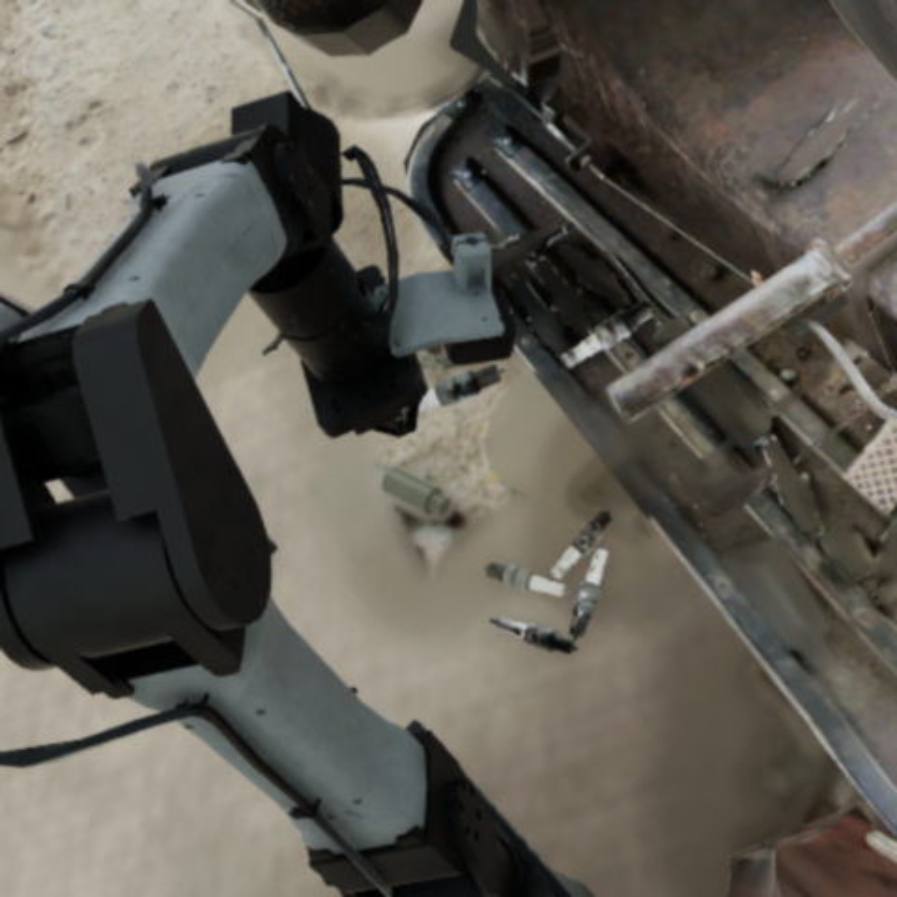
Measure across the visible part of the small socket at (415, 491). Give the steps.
True span ≈ 6.6 cm
Edges: (384, 476), (448, 508)
Span in the image = √((448 − 384)² + (508 − 476)²) = 72 px
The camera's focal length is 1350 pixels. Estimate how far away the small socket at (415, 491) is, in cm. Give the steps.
Distance from the camera = focal length × true span / span in the image = 1350 × 6.6 / 72 = 123.8 cm
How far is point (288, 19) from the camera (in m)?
0.94
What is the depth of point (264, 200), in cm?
65.2
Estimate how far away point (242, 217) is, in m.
0.63
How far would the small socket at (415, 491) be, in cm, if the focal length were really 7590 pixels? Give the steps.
Distance from the camera = focal length × true span / span in the image = 7590 × 6.6 / 72 = 695.8 cm
